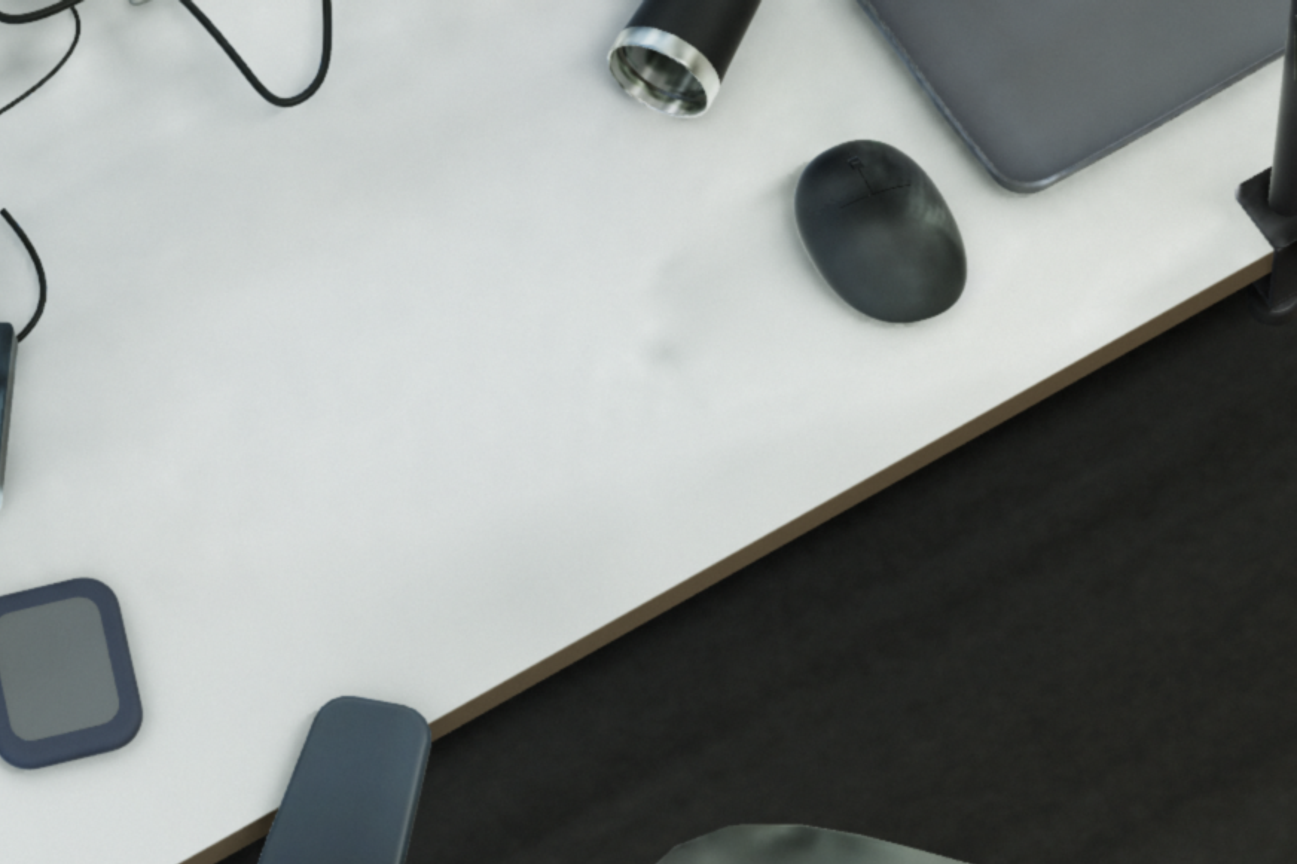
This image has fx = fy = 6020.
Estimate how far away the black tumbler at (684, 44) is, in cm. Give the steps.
Real span: about 7.0 cm
Edges: (630, 18), (728, 65)
Span in pixels = sqrt((728 - 630)^2 + (65 - 18)^2) = 109 px
Distance from the camera = focal length * real span / span in pixels = 6020 * 7.0 / 109 = 386.6 cm
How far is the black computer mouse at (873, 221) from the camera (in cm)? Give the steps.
Real span: about 12.7 cm
Edges: (830, 147), (928, 317)
Span in pixels = sqrt((928 - 830)^2 + (317 - 147)^2) = 196 px
Distance from the camera = focal length * real span / span in pixels = 6020 * 12.7 / 196 = 390.1 cm
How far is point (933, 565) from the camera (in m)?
4.581
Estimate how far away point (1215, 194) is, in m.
3.864
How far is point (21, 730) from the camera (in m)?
3.739
